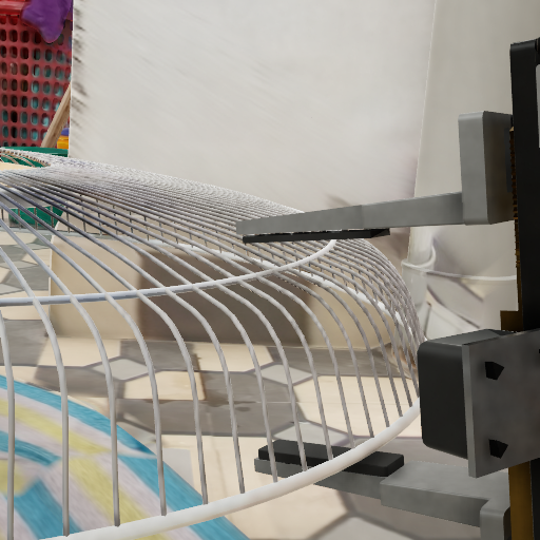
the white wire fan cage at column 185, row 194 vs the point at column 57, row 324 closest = the white wire fan cage at column 185, row 194
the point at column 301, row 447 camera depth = 21.8 centimeters
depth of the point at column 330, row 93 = 81.8 centimeters
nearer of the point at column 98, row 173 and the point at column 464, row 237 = the point at column 98, row 173
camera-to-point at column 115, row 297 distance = 21.5 centimeters
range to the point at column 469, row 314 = 76.3 centimeters
